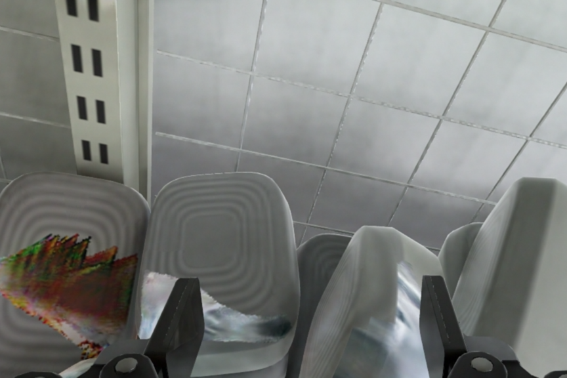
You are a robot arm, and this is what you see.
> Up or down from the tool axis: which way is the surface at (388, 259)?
down
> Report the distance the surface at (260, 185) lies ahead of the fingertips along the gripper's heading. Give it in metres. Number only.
0.16
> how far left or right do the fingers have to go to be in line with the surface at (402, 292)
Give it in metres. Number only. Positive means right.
0.04
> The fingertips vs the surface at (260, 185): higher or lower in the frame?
lower
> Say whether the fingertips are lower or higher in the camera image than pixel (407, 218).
lower
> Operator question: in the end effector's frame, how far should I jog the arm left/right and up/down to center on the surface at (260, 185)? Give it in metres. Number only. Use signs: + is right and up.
(-0.04, -0.03)
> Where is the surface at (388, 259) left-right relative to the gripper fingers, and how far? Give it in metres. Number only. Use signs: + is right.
0.03
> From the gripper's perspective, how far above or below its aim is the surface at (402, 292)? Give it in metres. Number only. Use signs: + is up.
-0.03
